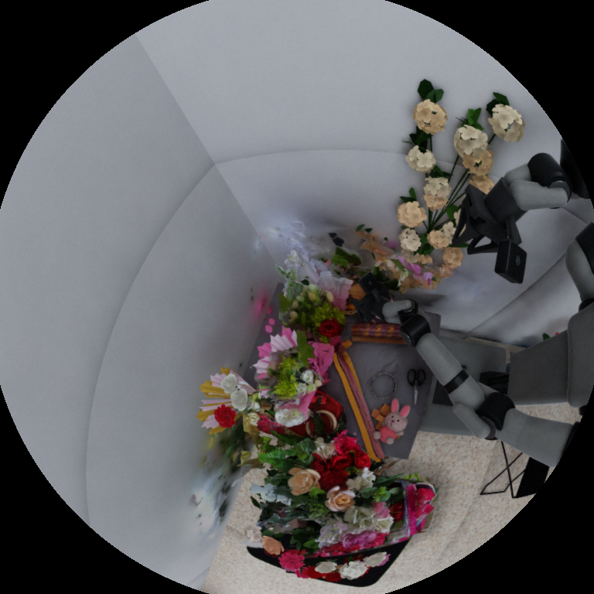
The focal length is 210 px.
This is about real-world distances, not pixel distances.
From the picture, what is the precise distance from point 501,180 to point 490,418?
39.6 cm

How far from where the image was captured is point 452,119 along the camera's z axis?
19.0 cm

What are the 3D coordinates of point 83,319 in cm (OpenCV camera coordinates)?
(-37.6, 4.0, 24.0)

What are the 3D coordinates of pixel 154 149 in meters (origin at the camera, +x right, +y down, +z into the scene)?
(-0.288, -0.297, 0.289)

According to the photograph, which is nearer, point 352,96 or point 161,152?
point 352,96

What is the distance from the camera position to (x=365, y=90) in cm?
21.0

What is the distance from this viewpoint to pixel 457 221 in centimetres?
33.5

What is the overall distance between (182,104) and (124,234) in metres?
0.32

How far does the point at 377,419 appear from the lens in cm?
54.2

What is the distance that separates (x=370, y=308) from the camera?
0.57m

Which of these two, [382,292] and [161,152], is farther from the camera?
[382,292]

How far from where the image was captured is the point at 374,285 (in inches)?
20.61

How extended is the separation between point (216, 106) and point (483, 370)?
136.7cm

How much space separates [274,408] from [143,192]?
58.6 centimetres

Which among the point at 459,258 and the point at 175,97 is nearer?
the point at 175,97

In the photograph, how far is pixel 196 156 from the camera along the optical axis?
1.293 ft

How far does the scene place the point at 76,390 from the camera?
0.712 feet
